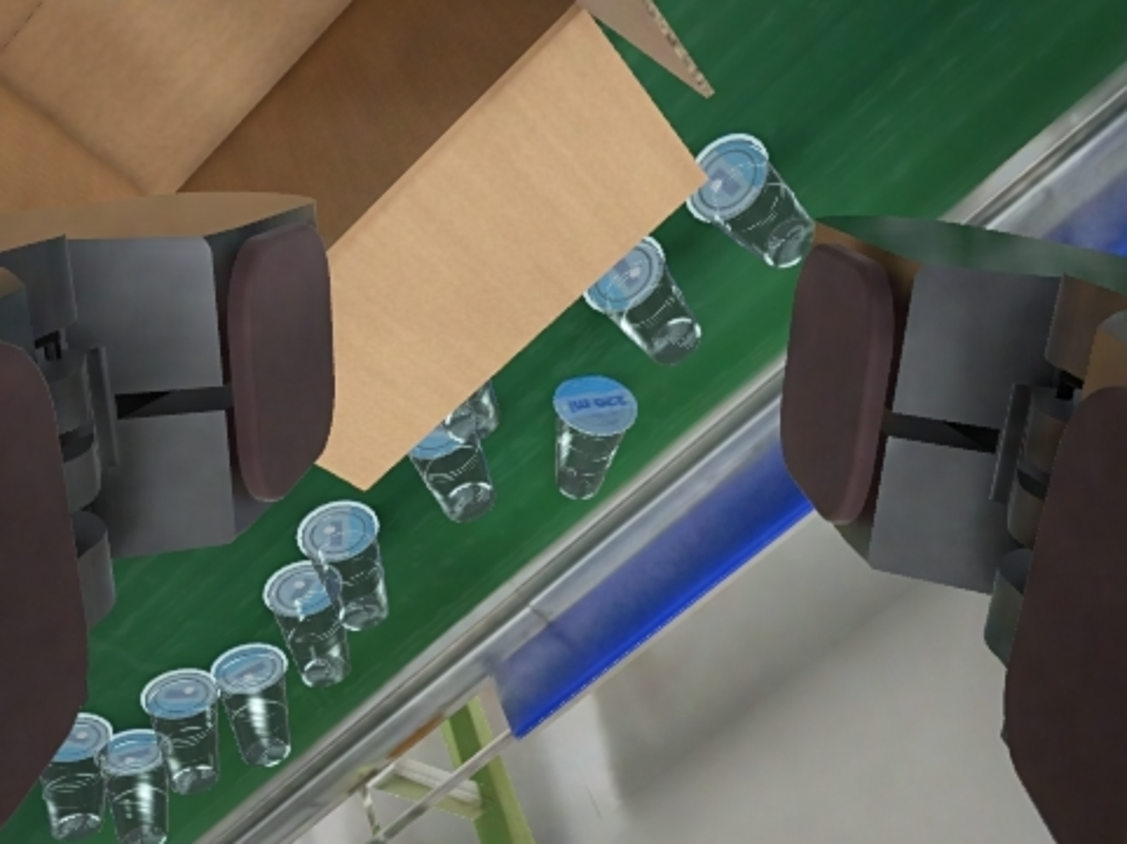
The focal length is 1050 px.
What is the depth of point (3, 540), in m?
0.067
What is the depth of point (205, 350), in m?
0.108
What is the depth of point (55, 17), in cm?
47.5
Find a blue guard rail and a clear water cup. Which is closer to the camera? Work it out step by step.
Blue guard rail: at (650, 606), depth ≈ 86.4 cm
Clear water cup: at (350, 526), depth ≈ 78.2 cm
Depths: 78.2 < 86.4
Closer to the camera: clear water cup
